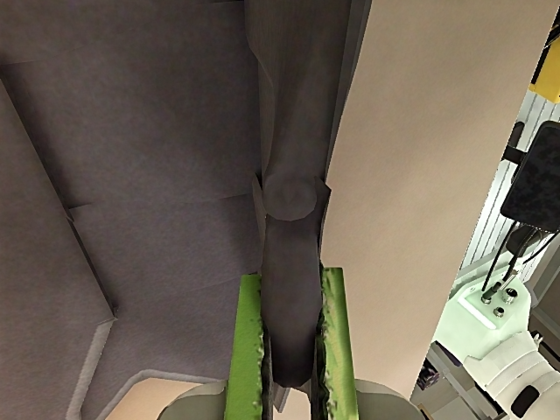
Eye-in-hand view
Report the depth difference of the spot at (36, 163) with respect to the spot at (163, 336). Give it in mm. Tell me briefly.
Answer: Close to -105 millimetres.
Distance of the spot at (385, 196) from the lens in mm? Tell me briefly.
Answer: Roughly 288 millimetres.
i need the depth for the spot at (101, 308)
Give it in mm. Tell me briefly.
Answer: It's 213 millimetres away.
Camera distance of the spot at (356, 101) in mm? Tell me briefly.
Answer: 221 millimetres, roughly.
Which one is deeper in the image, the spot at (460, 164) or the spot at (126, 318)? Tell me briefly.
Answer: The spot at (460, 164).
